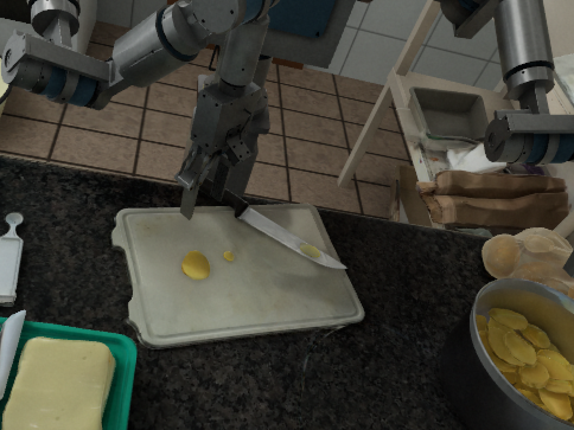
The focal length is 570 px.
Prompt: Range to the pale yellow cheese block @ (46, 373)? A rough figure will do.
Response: 63 cm

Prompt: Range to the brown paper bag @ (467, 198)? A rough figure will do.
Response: 171 cm

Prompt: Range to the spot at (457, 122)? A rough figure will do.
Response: 214 cm

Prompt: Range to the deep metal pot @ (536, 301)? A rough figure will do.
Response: 94 cm

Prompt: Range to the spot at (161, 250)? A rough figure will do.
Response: 89 cm

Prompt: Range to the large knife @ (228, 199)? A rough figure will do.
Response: 100 cm

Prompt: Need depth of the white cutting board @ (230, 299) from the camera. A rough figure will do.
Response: 86 cm

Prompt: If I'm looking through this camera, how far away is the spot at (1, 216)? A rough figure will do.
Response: 85 cm

